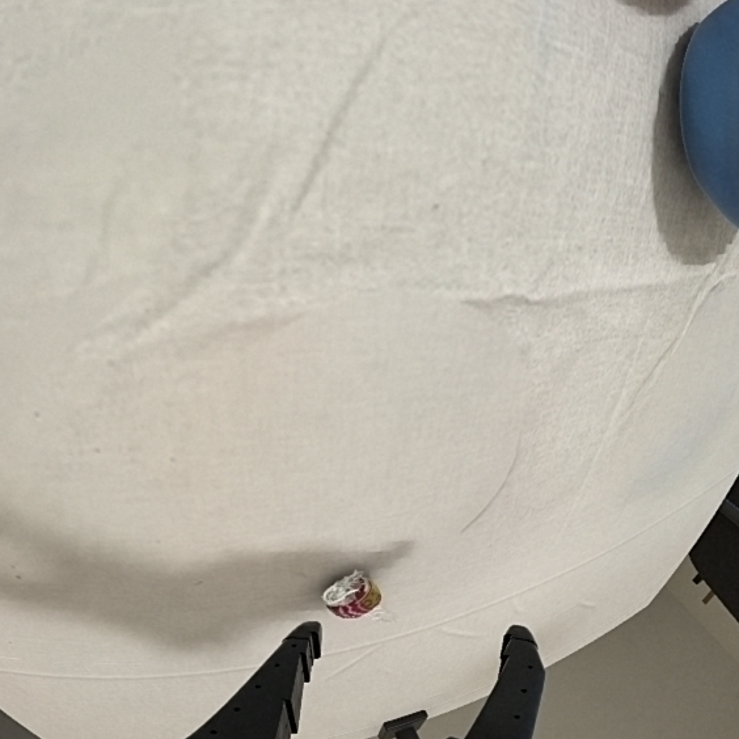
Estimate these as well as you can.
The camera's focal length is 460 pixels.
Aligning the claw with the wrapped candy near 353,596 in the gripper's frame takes 5 mm left and 31 mm down.
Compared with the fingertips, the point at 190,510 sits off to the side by 67 mm left.
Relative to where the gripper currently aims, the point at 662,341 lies 168 mm right and 77 mm up.
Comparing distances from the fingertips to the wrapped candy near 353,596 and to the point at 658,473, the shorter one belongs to the wrapped candy near 353,596.
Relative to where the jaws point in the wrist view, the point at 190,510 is 21 mm up.
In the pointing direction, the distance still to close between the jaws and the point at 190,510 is 37 mm.
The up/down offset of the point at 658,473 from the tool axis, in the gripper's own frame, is 39 mm down.
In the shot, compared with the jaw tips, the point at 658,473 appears higher.
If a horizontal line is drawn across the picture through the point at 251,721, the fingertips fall above it.
